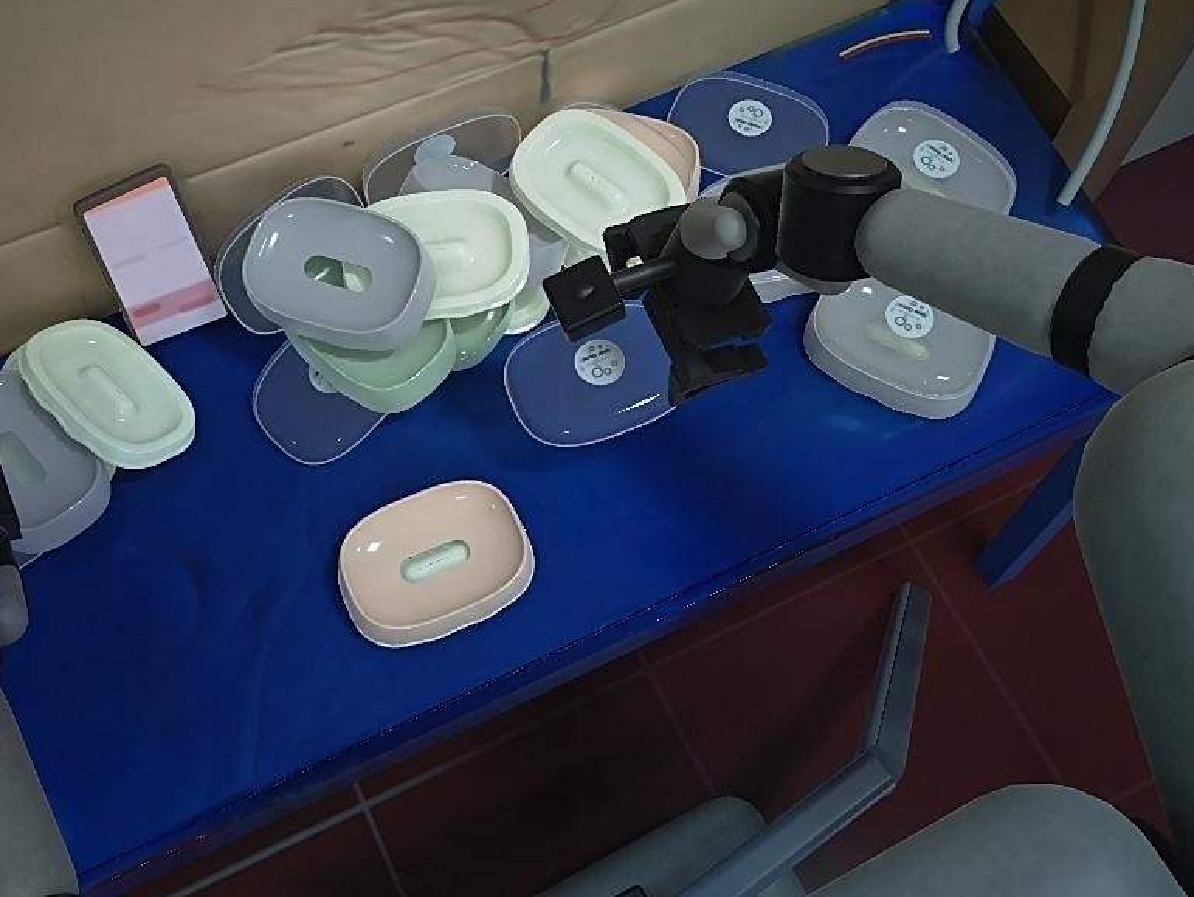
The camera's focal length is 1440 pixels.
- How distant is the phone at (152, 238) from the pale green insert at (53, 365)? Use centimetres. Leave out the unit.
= 12.5
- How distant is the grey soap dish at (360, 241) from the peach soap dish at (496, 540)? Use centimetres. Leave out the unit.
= 23.8
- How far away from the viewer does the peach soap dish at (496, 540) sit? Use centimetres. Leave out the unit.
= 103.8
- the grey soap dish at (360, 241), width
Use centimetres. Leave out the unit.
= 14.0
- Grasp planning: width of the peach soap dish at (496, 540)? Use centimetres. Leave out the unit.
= 13.5
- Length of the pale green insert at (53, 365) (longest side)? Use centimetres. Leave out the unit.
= 13.9
